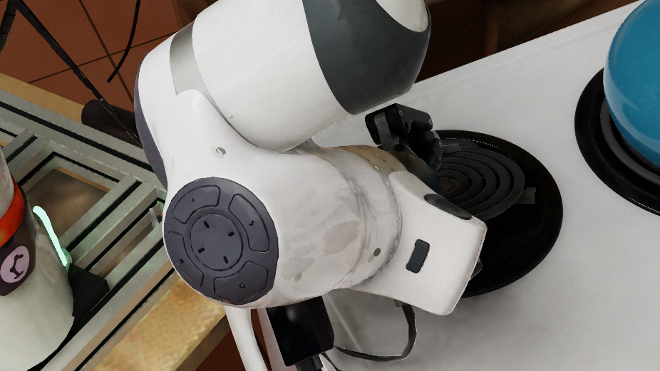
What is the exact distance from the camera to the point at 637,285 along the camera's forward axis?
36.52 inches

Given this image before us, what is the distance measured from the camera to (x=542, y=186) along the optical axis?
100.6 centimetres

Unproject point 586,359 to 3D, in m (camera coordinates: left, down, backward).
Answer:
(-0.187, 0.127, -0.882)

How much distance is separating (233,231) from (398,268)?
0.151 m

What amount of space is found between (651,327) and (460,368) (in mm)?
146

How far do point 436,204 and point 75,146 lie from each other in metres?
0.662

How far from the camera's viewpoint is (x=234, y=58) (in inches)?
26.13

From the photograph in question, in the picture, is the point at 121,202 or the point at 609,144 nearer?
the point at 609,144

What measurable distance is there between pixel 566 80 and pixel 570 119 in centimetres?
5.4

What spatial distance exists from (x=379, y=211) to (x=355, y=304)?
23.1 cm

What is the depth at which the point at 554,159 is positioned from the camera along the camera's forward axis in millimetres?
1036

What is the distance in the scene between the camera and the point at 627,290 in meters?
0.925

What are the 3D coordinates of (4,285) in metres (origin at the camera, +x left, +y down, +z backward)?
(0.277, 0.085, -1.033)

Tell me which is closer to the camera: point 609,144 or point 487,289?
point 487,289

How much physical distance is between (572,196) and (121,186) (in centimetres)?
49.5

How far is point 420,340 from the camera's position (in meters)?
0.912

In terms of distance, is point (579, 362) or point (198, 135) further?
point (579, 362)

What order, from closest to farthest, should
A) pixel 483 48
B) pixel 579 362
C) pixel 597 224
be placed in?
1. pixel 579 362
2. pixel 597 224
3. pixel 483 48

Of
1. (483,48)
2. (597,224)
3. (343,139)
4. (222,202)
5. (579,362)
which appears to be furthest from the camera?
(483,48)

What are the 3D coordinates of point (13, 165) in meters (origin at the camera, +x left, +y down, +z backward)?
(0.341, -0.021, -1.304)

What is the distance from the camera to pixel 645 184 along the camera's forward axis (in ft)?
3.342

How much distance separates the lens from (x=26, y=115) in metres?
1.366

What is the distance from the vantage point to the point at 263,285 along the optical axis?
644 millimetres
